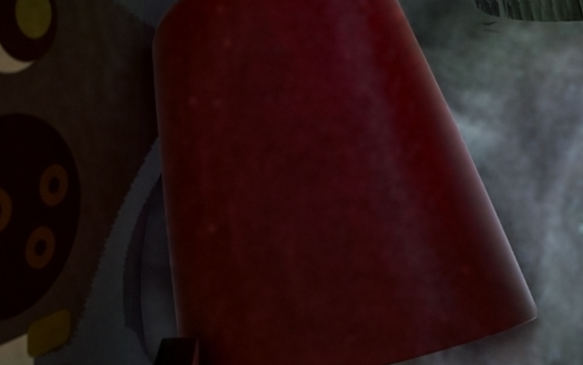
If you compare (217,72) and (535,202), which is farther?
(535,202)

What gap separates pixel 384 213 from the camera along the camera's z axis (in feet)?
0.470

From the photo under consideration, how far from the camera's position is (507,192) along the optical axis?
18.2cm

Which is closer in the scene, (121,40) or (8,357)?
(8,357)

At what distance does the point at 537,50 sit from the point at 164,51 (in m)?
0.099

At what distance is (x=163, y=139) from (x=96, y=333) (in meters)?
0.052

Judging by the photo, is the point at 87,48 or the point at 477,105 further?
the point at 477,105

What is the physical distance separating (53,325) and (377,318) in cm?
7.6

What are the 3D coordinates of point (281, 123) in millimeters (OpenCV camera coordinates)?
(-2, -12, 149)

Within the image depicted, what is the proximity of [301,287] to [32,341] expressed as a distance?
0.063m

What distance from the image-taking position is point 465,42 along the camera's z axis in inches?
8.07

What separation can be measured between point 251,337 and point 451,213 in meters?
0.047

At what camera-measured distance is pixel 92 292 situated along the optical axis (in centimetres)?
18.0

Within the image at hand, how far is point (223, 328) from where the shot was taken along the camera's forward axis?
147 millimetres

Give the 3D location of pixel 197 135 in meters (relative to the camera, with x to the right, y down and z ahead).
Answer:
(-0.020, -0.010, 0.158)

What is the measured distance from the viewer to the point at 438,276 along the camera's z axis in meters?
0.141

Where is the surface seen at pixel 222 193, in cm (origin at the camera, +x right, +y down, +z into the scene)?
(-1.4, 0.2, 15.1)

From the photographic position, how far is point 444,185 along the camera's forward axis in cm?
15.1

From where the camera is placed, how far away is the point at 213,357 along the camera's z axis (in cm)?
14.8

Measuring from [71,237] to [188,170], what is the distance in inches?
1.33

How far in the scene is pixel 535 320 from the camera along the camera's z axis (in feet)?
0.547
